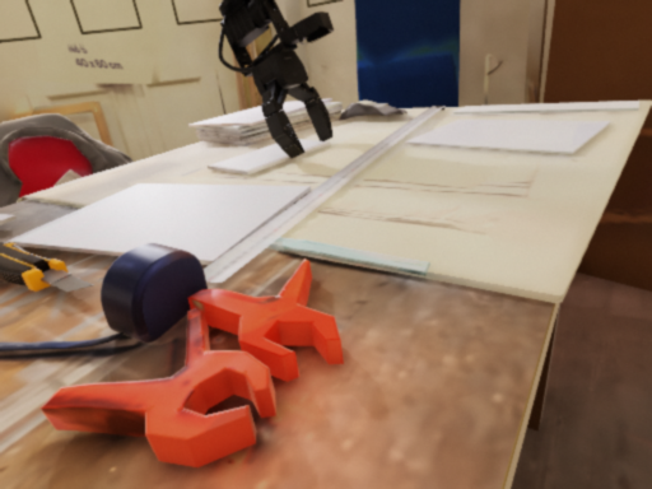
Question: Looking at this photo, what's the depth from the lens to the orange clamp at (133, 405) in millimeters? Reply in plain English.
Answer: The depth of the orange clamp at (133, 405) is 197 millimeters.

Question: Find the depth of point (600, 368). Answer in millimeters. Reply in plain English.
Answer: From where the picture was taken, point (600, 368) is about 1121 millimeters away.

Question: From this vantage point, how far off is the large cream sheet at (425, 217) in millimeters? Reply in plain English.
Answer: In this image, the depth of the large cream sheet at (425, 217) is roughly 399 millimeters.

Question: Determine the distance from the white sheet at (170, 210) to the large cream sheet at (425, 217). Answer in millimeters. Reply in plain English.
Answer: distance from the white sheet at (170, 210) to the large cream sheet at (425, 217) is roughly 306 millimeters

